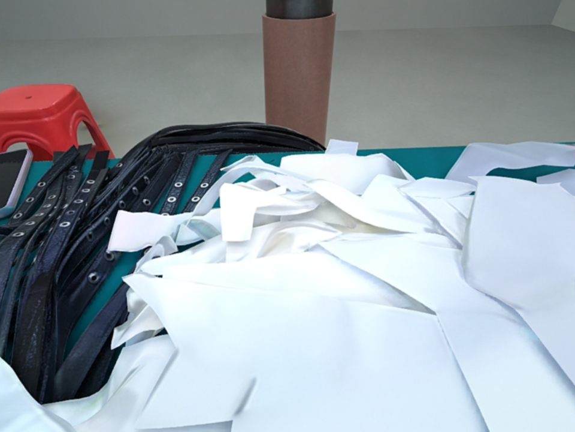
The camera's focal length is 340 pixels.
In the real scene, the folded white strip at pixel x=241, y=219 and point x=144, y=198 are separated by 21.0 cm, point to point.
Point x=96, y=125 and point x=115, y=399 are 165.1 cm apart.
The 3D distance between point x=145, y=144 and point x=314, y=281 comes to 39.3 cm.
